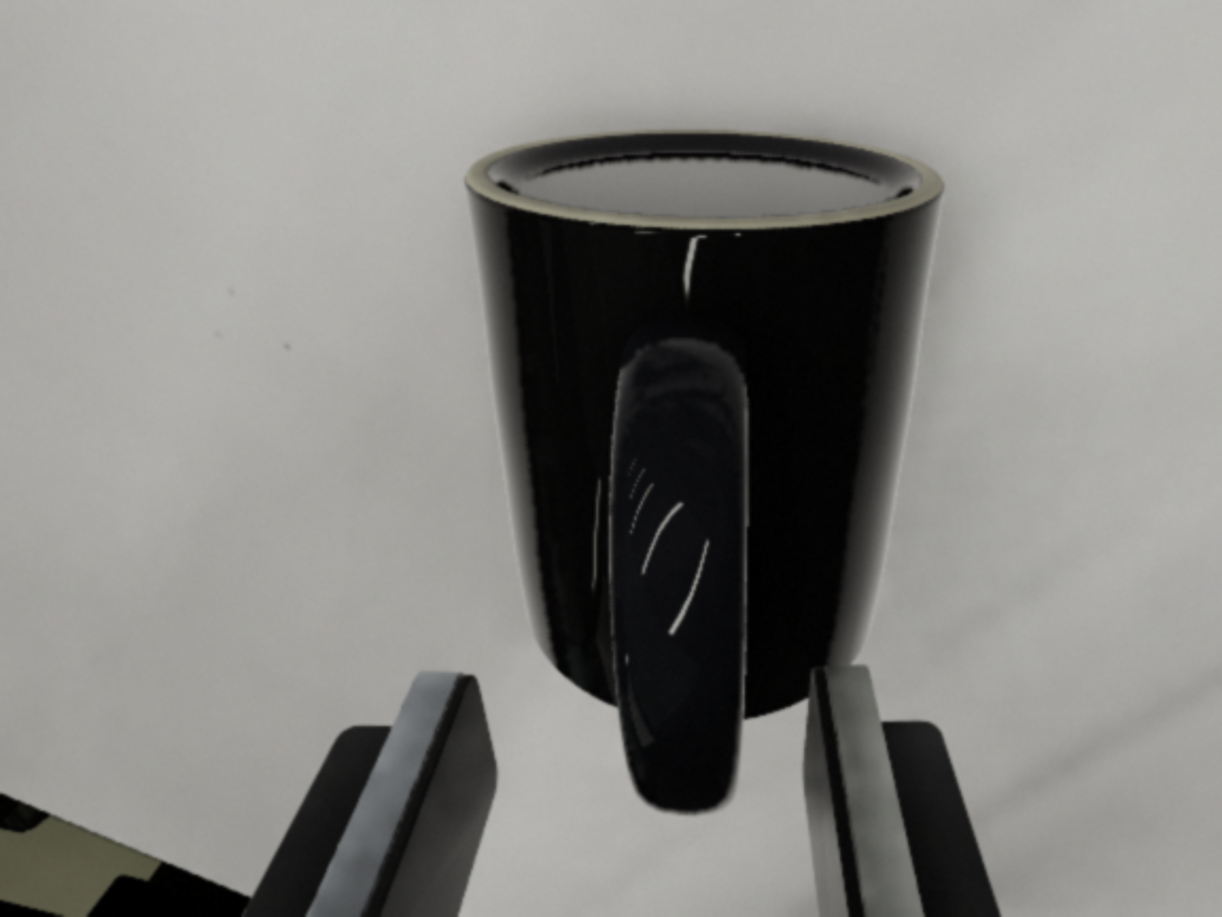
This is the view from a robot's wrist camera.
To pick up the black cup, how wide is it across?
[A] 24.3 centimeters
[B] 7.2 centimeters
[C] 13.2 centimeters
B
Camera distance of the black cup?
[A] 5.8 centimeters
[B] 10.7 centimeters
B
